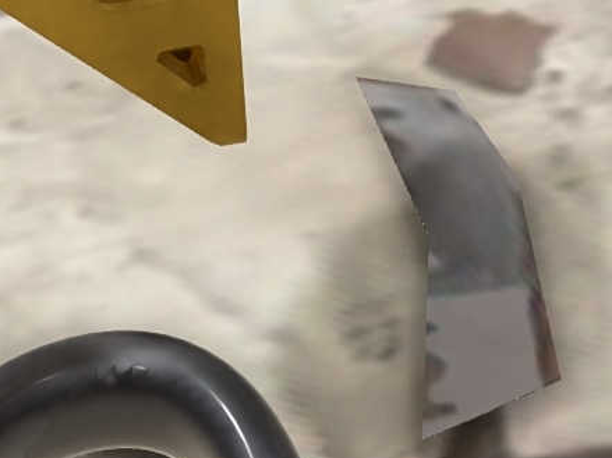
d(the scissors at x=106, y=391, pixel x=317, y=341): 3 centimetres.
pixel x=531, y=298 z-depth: 41 centimetres.
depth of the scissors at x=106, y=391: 39 centimetres.
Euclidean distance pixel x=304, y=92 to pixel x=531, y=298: 4 centimetres.
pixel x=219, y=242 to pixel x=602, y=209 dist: 4 centimetres.
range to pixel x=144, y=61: 37 centimetres.
